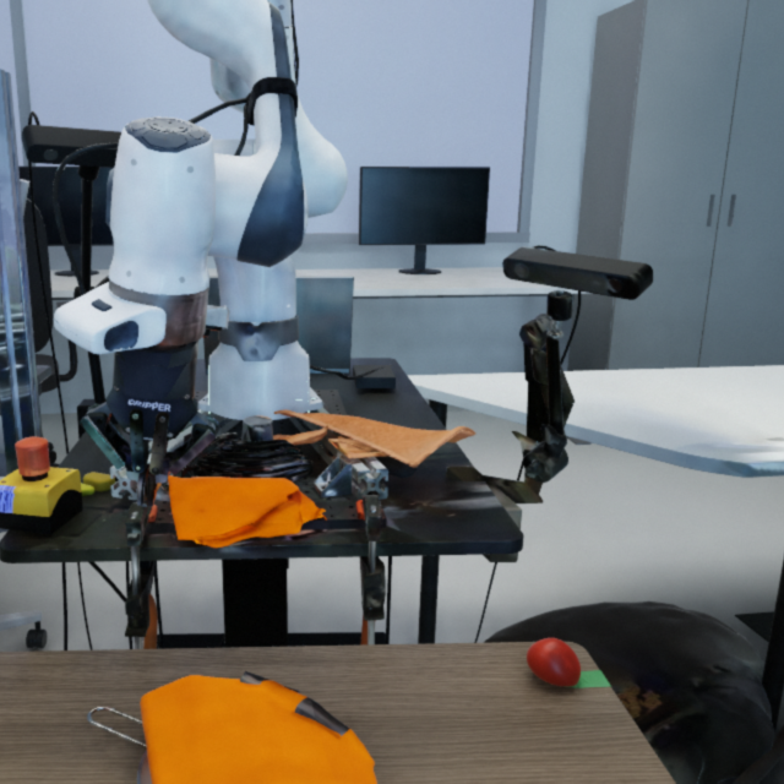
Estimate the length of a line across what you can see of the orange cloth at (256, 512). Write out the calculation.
True size ≈ 17.4 cm
Opposite edges: (171, 510), (322, 514)
Size in the image = √((322 − 171)² + (514 − 510)²) = 151 px
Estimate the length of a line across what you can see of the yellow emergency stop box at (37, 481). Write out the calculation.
True size ≈ 11.0 cm
Opposite edges: (37, 437), (37, 532)
Size in the image = 532 − 437 = 95 px
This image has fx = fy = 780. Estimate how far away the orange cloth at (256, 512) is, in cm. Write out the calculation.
Distance = focal length × true size ÷ size in the image = 780 × 17.4 ÷ 151 = 89.9 cm
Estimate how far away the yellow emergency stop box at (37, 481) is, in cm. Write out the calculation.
Distance = focal length × true size ÷ size in the image = 780 × 11.0 ÷ 95 = 90.3 cm
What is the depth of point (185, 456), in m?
0.745
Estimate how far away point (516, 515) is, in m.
1.049
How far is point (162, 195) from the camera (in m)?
0.618
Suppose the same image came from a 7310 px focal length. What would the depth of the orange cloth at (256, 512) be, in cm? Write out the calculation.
Distance = focal length × true size ÷ size in the image = 7310 × 17.4 ÷ 151 = 842.3 cm
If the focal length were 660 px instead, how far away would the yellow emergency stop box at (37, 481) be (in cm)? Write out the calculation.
Distance = focal length × true size ÷ size in the image = 660 × 11.0 ÷ 95 = 76.4 cm
